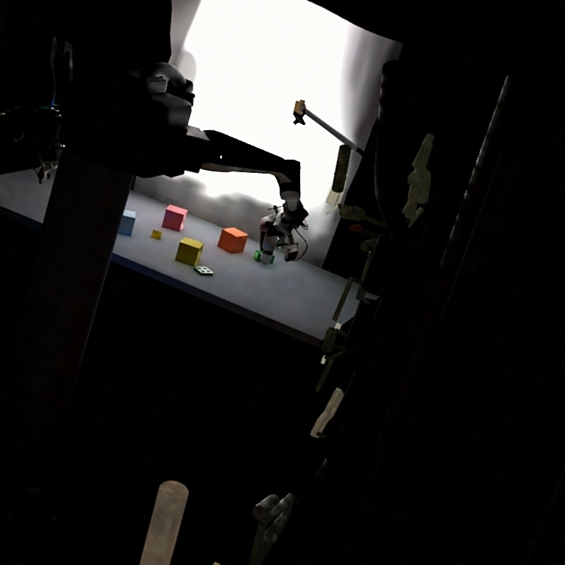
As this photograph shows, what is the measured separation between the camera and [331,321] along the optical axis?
10.424 feet

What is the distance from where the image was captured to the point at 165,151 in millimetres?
2755

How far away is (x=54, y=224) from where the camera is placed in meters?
2.799

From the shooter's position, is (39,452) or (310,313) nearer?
(39,452)

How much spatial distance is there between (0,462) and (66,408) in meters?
0.220

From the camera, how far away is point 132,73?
276.1 centimetres

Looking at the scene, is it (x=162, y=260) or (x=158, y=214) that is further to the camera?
(x=158, y=214)

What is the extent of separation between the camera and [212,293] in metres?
3.114

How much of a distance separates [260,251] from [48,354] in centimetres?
86.1

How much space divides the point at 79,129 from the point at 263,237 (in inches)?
35.22

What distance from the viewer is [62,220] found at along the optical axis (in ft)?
9.152

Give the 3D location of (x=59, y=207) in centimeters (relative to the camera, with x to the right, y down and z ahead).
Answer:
(-54.7, -18.3, 278.6)

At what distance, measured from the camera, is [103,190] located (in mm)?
2736

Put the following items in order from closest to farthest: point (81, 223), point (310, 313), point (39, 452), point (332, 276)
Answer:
point (81, 223) → point (39, 452) → point (310, 313) → point (332, 276)

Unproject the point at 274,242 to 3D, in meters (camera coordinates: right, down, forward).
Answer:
(-0.025, -0.121, 3.423)

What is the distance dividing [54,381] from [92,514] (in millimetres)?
391

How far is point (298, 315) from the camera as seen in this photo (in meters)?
3.145
